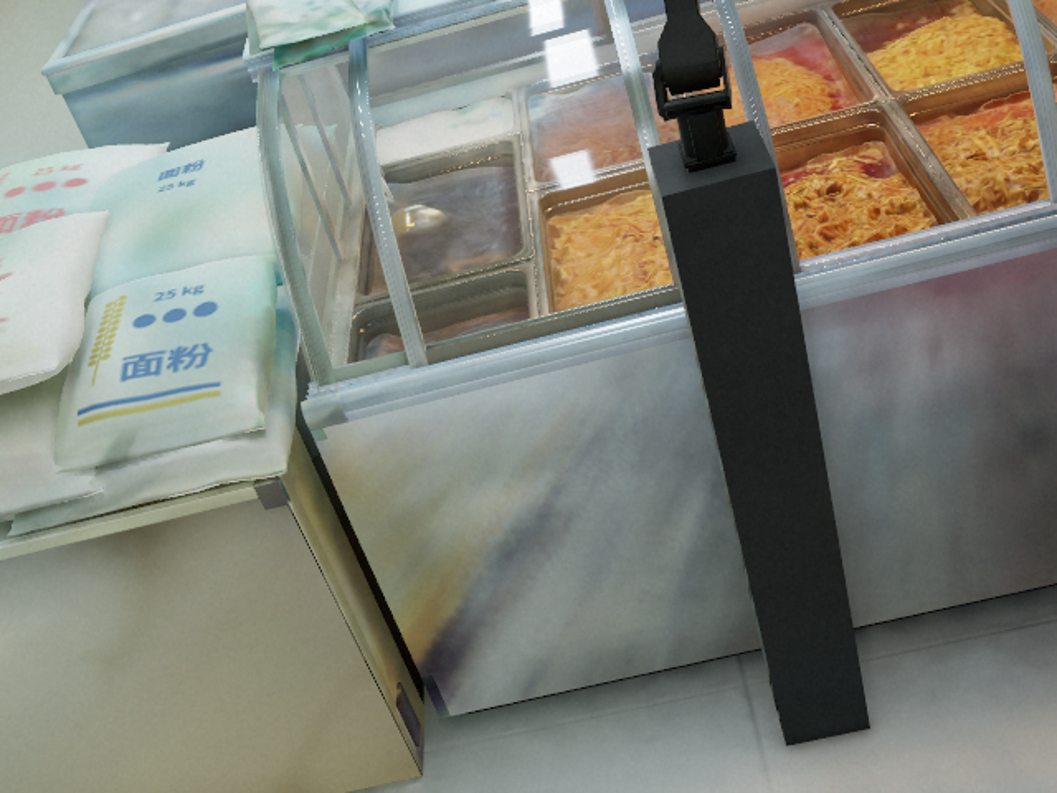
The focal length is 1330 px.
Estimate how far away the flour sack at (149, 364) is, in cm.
203.5
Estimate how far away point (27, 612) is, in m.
2.059
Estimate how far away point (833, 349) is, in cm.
193.7
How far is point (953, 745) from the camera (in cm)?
211.5
